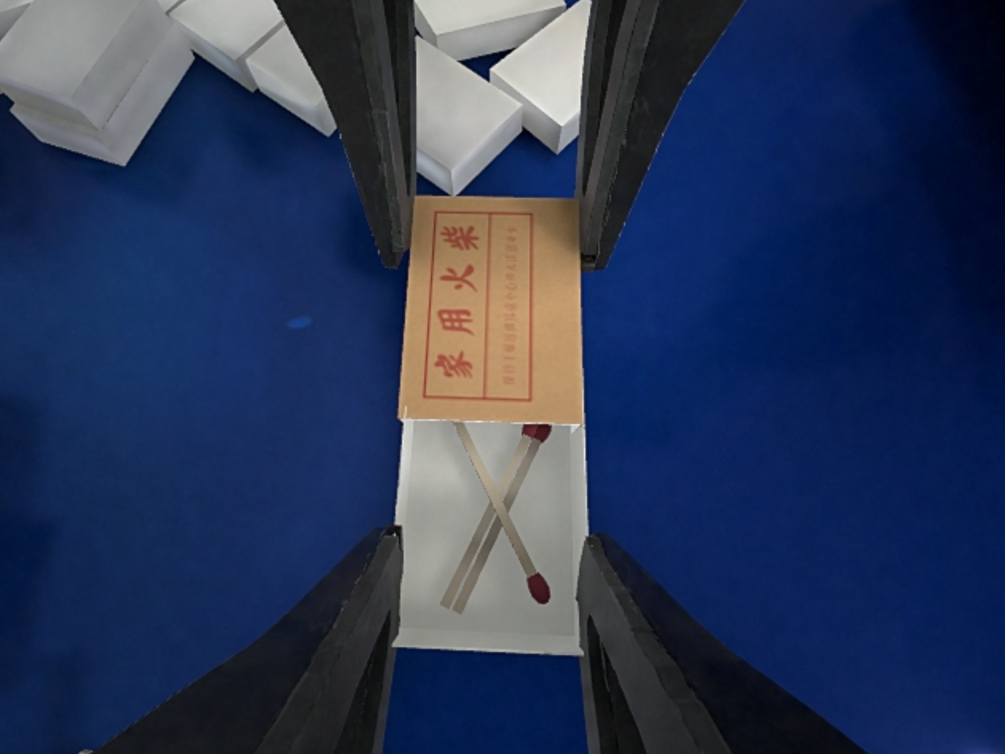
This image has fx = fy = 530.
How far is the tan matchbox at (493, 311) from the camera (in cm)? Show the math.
True size ≈ 3.6 cm
Edge pixels: (407, 306), (580, 316)
Size in pixels = √((580 − 407)² + (316 − 306)²) = 173 px
Distance from the camera = focal length × true size ÷ size in pixels = 530 × 3.6 ÷ 173 = 11.0 cm
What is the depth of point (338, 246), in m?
0.171
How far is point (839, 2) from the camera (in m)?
0.203
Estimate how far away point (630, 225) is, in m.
0.172
